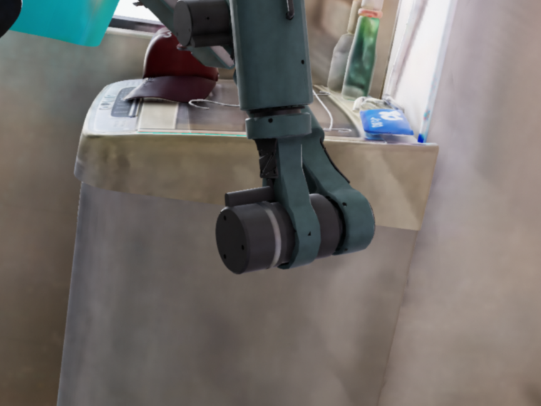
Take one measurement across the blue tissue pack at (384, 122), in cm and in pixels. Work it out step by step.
True size ≈ 6.5 cm
Endpoints: (361, 122), (408, 122)
Apparent size = 408 - 361 = 47 px
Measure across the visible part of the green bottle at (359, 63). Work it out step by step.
True size ≈ 16.0 cm
Endpoints: (353, 100), (370, 10)
Apparent size = sqrt((370 - 353)^2 + (100 - 10)^2) = 92 px
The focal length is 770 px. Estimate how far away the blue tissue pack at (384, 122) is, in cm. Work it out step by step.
Distance = focal length * true size / apparent size = 770 * 6.5 / 47 = 106.5 cm
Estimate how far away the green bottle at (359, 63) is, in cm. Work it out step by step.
Distance = focal length * true size / apparent size = 770 * 16.0 / 92 = 133.9 cm
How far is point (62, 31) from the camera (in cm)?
138.2
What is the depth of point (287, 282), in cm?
111.1
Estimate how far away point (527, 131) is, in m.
1.068
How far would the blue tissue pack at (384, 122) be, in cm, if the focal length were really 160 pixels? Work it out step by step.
Distance = focal length * true size / apparent size = 160 * 6.5 / 47 = 22.1 cm
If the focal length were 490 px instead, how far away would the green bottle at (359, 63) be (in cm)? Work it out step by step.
Distance = focal length * true size / apparent size = 490 * 16.0 / 92 = 85.2 cm
